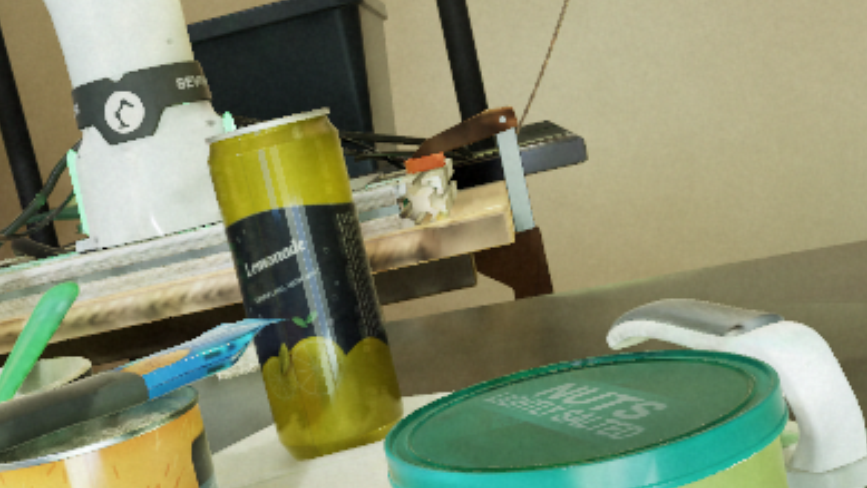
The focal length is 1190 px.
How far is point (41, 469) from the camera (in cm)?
36.7
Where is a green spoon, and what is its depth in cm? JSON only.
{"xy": [56, 297], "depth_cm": 58.3}
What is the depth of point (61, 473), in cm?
36.8
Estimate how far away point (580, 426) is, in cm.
24.8
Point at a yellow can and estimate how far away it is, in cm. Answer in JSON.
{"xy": [302, 219], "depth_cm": 48.5}
